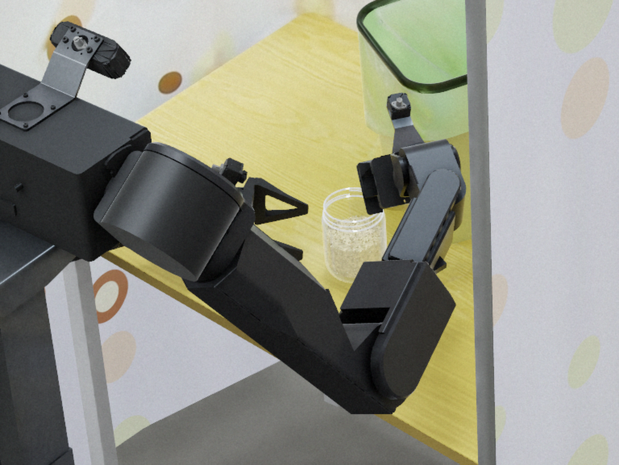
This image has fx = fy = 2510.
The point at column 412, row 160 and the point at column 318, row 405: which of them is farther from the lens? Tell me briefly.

Probably the point at column 318, row 405.

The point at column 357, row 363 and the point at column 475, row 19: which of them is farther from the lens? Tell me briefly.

Probably the point at column 357, row 363.

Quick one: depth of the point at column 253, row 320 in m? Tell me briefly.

Its depth is about 2.76 metres.

